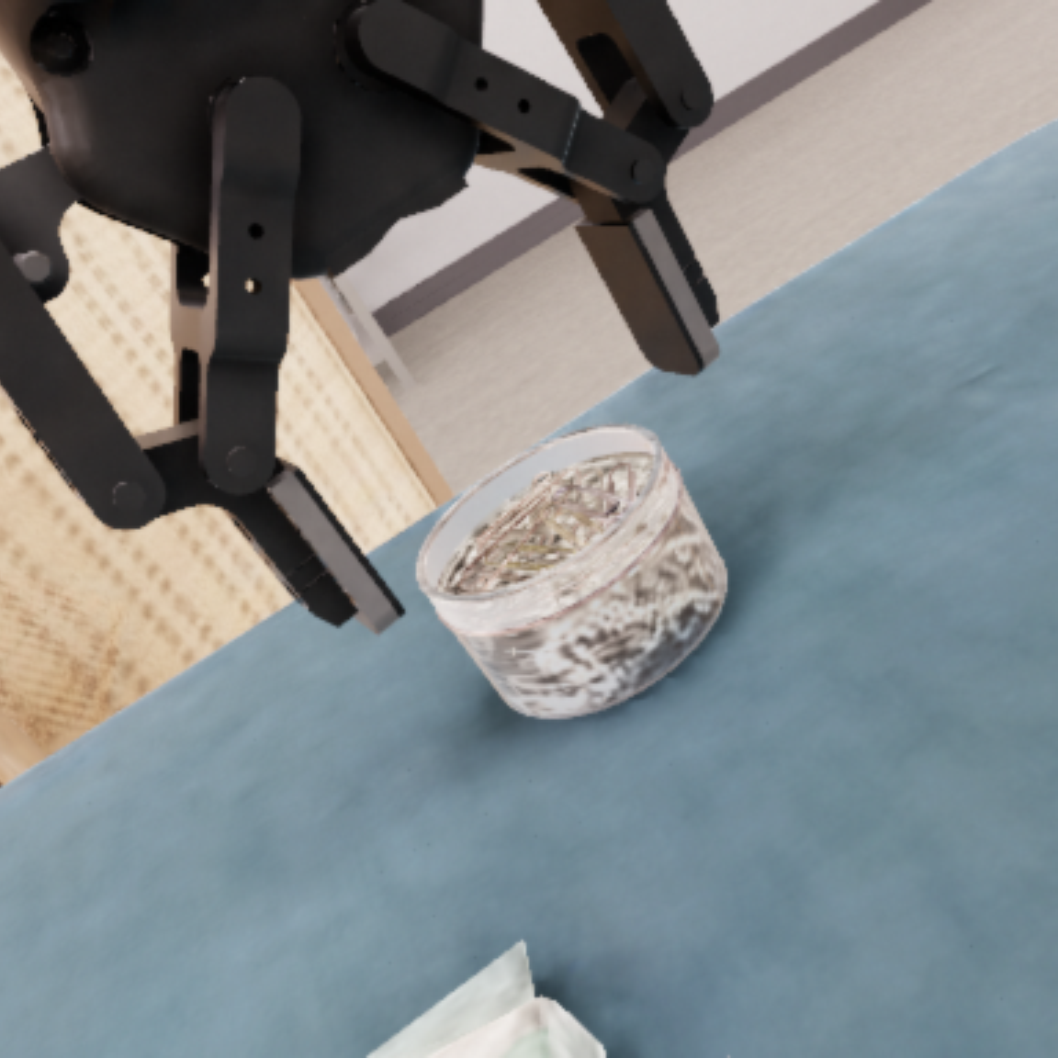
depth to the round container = 247 mm
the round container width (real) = 56 mm
